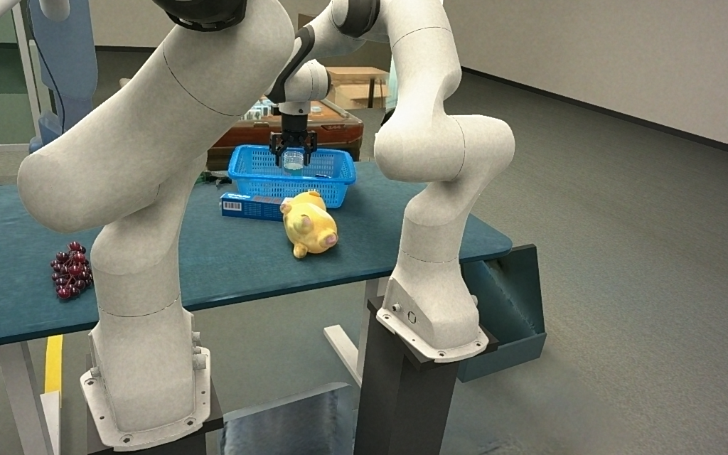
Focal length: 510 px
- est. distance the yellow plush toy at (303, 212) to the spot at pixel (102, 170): 632 mm
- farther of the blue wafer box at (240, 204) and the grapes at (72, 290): The blue wafer box
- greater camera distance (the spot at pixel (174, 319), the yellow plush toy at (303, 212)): The yellow plush toy at (303, 212)
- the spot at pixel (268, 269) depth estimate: 1125 mm
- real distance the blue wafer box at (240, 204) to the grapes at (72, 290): 466 mm
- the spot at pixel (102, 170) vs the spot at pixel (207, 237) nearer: The spot at pixel (102, 170)
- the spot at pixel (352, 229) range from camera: 1340 mm
